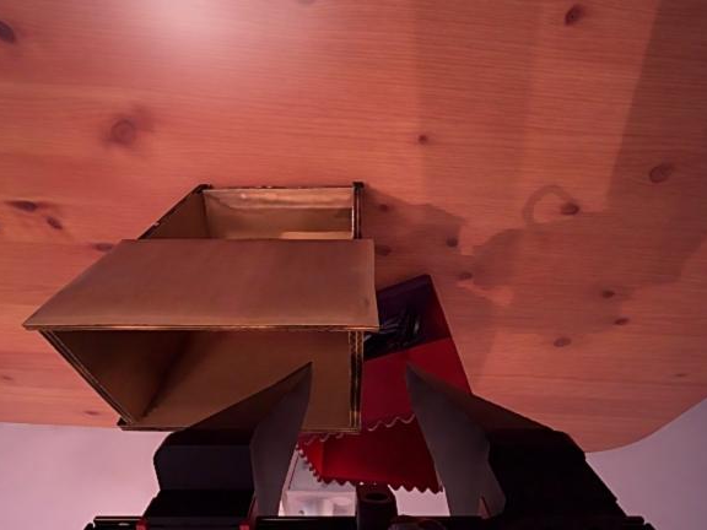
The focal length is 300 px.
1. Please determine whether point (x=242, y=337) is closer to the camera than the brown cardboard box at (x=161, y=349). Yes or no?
No.
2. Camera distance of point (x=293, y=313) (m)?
0.133 meters.
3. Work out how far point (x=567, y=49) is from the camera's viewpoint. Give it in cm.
22.1 centimeters.
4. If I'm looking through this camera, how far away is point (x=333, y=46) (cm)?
21.6 centimeters.
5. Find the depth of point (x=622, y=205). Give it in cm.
29.4 centimeters.
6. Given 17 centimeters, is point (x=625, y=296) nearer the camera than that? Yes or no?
No.
